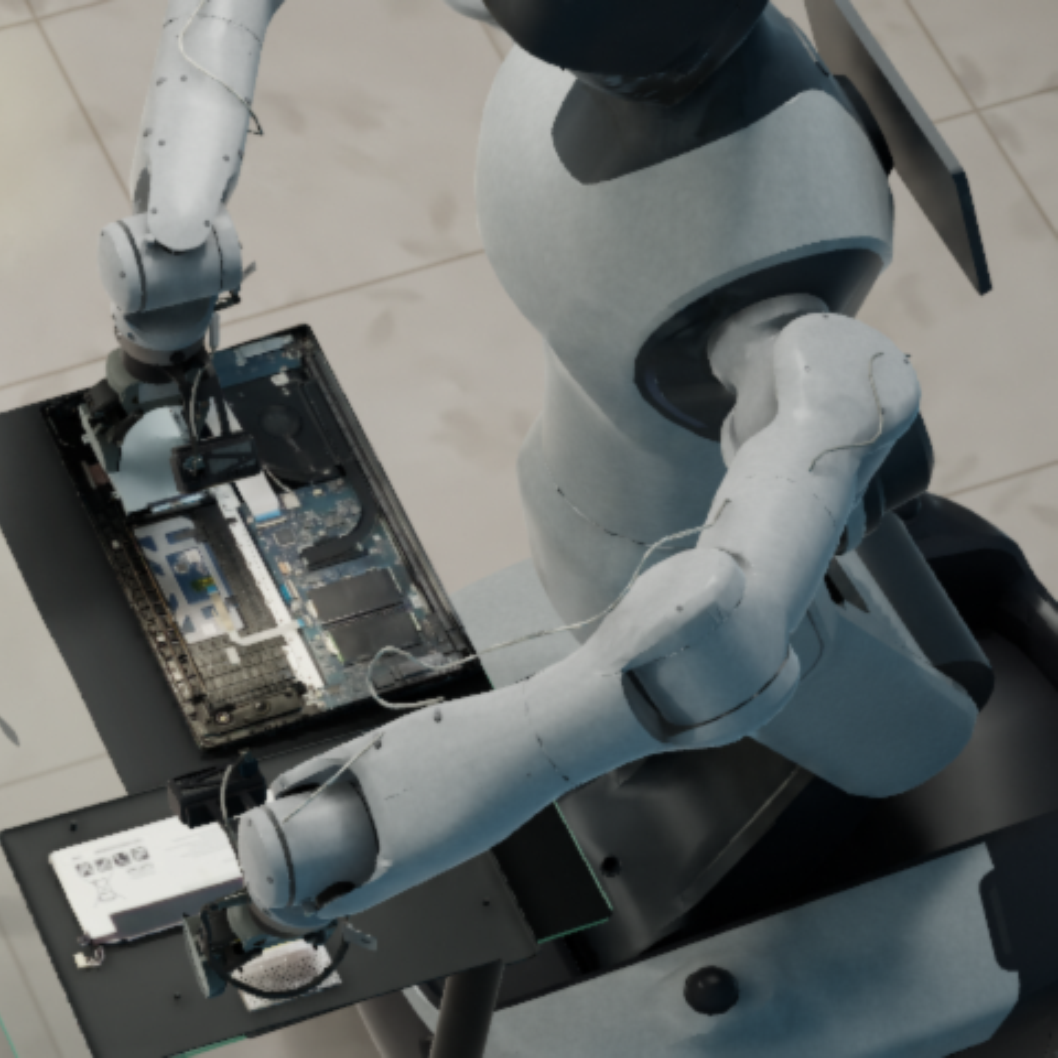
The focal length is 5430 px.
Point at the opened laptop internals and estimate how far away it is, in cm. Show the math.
Location: (349, 547)
Endpoints: (125, 594), (384, 471)
Apparent span = √((384 - 125)² + (594 - 471)²) = 287 px
Real span ≈ 24.9 cm
Depth = focal length × real span / apparent span = 5430 × 24.9 / 287 = 471.1 cm
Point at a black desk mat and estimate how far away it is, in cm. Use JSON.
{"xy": [34, 479], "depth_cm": 449.6}
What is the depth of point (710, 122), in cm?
394.0
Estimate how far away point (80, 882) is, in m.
4.258
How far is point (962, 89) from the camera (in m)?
5.843
